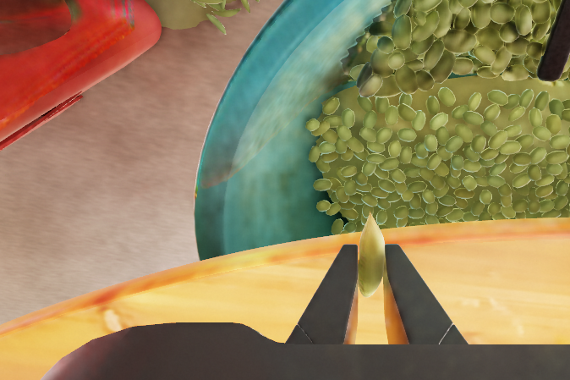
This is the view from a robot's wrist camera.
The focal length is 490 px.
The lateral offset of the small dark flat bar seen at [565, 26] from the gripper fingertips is 4 in to the right.
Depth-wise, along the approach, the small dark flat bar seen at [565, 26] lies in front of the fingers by 6 in.
